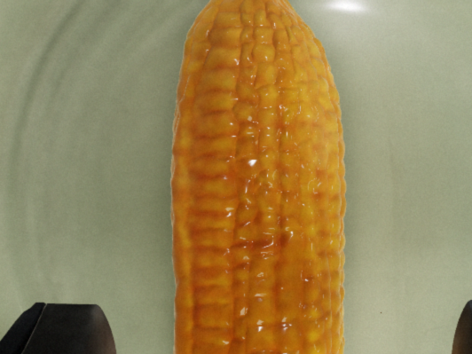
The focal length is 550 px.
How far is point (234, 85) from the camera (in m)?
0.11
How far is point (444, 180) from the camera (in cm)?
14.7
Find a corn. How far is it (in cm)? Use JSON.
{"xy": [255, 223], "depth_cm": 11.2}
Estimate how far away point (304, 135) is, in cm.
11.4
